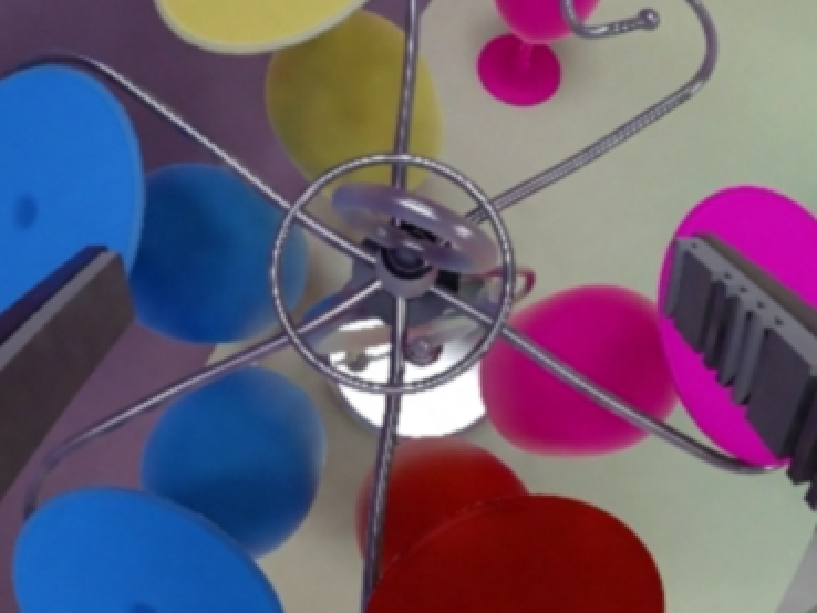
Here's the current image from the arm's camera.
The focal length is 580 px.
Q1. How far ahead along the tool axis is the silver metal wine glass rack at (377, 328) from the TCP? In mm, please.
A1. 150 millimeters

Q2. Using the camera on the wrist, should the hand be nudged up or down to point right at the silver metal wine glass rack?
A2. down

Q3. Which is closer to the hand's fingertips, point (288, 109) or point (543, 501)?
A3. point (543, 501)

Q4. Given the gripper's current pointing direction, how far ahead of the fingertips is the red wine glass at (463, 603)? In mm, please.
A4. 5 millimeters

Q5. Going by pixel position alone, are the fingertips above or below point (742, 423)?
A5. above

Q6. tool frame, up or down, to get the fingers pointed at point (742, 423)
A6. down

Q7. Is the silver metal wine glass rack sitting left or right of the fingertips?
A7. left

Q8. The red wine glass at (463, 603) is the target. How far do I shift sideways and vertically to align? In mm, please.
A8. 12 millimeters right, 85 millimeters down

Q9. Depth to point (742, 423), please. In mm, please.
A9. 123 millimeters

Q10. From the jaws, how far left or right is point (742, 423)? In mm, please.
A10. 81 millimeters right

